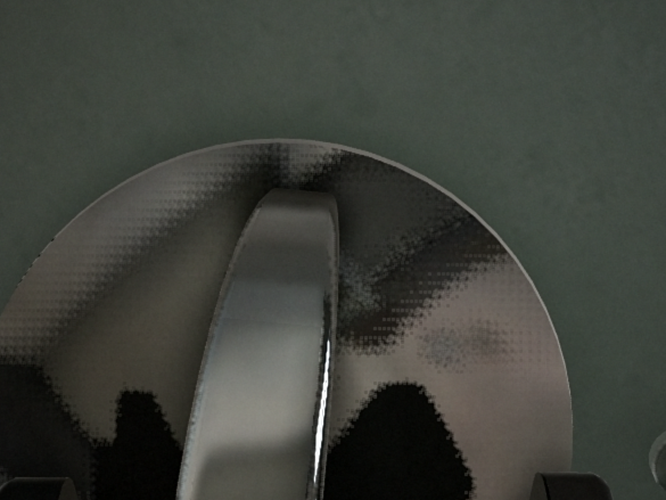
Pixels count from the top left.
Q1. depth of the surface at column 470, row 398
Answer in cm. Answer in JSON.
A1. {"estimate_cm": 11.7}

Q2. what's the real distance the surface at column 470, row 398 to the surface at column 75, row 467
Answer in cm. Answer in JSON.
A2. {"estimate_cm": 4.8}

Q3. How far from the camera would you say the surface at column 75, row 467 is, in cm? Answer in JSON.
A3. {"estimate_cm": 11.8}

Q4. What is the depth value of the surface at column 551, row 393, in cm? Answer in JSON.
A4. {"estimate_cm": 11.9}

Q5. So how far away from us is the surface at column 470, row 226 in this picture, in cm? Answer in JSON.
A5. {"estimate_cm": 11.5}

Q6. Give the depth of the surface at column 354, row 360 relative to the camera. Answer in cm. Answer in JSON.
A6. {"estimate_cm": 11.5}

